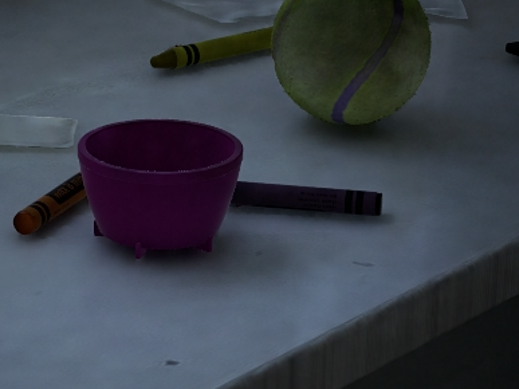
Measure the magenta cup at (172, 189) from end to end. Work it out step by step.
Physical span: about 5.4 cm
Edges: (84, 189), (234, 189)
Apparent span = 234 - 84 = 150 px
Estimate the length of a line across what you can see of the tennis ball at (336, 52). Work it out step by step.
Physical span: about 6.4 cm
Edges: (269, 52), (430, 52)
Apparent span = 430 - 269 = 161 px
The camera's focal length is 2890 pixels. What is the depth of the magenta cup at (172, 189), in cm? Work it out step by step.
Depth = focal length * physical span / apparent span = 2890 * 5.4 / 150 = 104.0 cm
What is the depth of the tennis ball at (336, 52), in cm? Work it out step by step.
Depth = focal length * physical span / apparent span = 2890 * 6.4 / 161 = 114.9 cm
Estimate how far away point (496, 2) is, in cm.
134.0
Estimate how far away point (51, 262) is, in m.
1.03
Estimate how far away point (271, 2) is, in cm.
132.5
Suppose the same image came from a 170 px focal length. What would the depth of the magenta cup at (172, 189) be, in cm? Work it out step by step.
Depth = focal length * physical span / apparent span = 170 * 5.4 / 150 = 6.1 cm
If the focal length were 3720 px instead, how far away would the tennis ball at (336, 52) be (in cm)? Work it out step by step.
Depth = focal length * physical span / apparent span = 3720 * 6.4 / 161 = 147.9 cm
